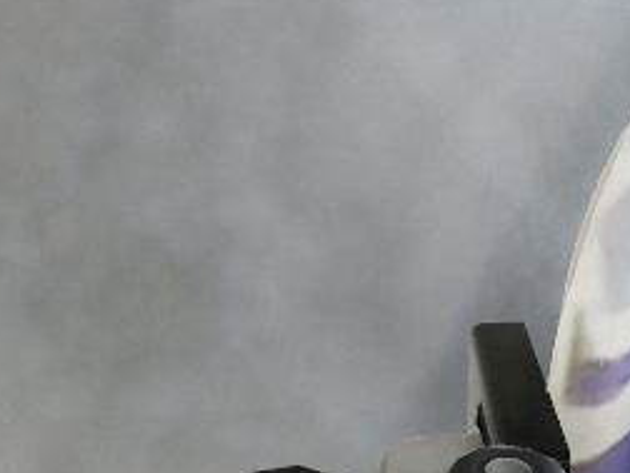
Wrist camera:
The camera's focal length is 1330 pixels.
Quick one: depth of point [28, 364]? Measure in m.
roughly 0.155m
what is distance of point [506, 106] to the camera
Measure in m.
roughly 0.182m
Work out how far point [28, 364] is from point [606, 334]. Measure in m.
roughly 0.066m
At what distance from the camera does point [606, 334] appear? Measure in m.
roughly 0.140m
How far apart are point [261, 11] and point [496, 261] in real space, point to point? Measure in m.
roughly 0.053m
